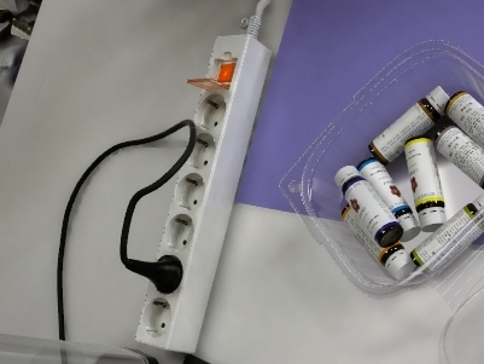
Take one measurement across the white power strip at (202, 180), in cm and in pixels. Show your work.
Actual span ≈ 5.9 cm
Opposite edges: (178, 174), (236, 189)
Apparent span = √((236 − 178)² + (189 − 174)²) = 60 px
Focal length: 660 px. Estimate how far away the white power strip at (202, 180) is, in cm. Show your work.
Depth = focal length × actual span / apparent span = 660 × 5.9 / 60 = 64.9 cm
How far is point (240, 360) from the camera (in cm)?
61.6
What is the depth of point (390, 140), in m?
0.553
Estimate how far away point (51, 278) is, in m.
0.795
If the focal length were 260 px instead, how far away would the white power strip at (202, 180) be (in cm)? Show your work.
Depth = focal length × actual span / apparent span = 260 × 5.9 / 60 = 25.6 cm
